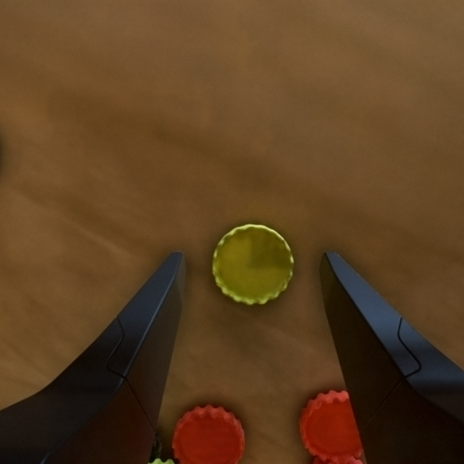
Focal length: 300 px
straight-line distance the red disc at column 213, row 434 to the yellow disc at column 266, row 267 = 3.2 in.
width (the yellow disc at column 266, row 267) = 1.3 in.
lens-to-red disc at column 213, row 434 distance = 5.2 in.
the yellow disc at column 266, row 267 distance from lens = 4.7 in.
